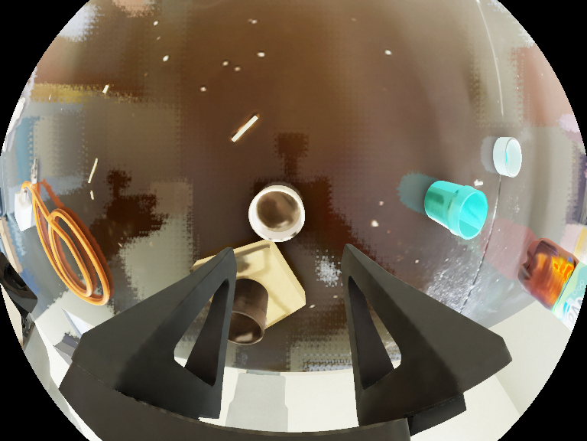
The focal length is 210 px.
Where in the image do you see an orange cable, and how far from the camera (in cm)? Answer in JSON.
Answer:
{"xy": [79, 260], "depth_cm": 15.2}

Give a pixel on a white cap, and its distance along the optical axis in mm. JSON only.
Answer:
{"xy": [268, 221], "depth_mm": 141}

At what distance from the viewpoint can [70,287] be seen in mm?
169

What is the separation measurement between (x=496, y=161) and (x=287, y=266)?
215mm

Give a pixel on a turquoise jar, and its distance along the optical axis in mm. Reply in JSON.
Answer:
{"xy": [470, 207], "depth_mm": 114}

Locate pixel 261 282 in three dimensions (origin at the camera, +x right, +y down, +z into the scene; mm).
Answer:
(-23, 44, 142)

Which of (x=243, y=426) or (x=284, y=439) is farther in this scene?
(x=243, y=426)

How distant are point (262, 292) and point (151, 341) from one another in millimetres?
104

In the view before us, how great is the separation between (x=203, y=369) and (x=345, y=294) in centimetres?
7.0

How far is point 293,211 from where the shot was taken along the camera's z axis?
139 mm

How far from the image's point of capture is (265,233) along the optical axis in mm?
136

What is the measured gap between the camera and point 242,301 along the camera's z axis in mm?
114

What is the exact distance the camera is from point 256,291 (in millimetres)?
129

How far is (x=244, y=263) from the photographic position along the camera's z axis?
5.39 inches

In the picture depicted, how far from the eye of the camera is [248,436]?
1.7cm

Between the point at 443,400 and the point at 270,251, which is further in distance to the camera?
the point at 270,251

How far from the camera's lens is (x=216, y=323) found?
7.6 cm

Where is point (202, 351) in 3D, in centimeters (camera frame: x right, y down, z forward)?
(-3.8, 5.4, 6.8)

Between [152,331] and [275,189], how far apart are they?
101mm

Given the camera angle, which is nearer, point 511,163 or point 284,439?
point 284,439
